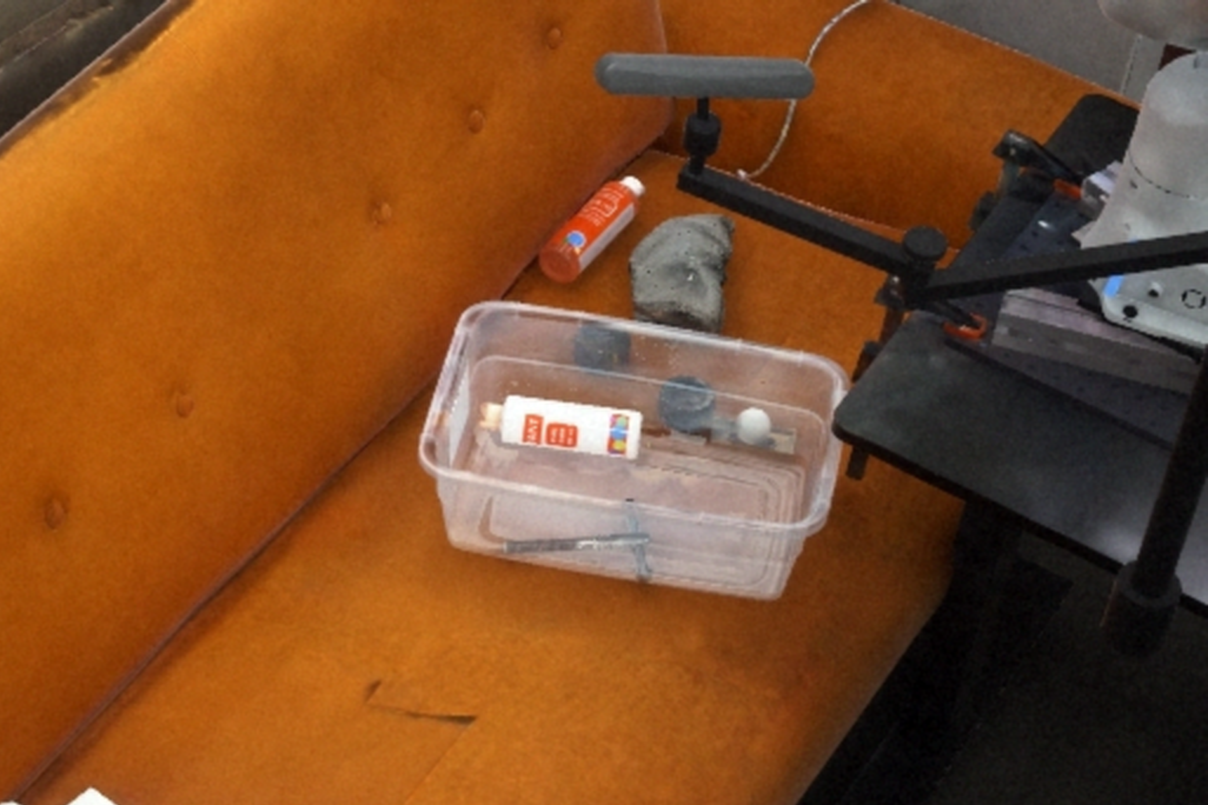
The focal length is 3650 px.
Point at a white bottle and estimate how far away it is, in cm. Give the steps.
Position in the image: (585, 429)
Endpoints: (501, 417), (639, 435)
Size in pixels = sqrt((639 - 501)**2 + (435 - 417)**2) = 139 px
Physical size ~ 14.3 cm
Distance = focal length * physical size / size in pixels = 3650 * 14.3 / 139 = 375.5 cm
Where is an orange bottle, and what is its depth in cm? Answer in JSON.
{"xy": [575, 248], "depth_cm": 395.4}
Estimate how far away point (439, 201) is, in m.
3.77
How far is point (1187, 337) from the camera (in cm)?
342.2
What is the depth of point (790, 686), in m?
3.60
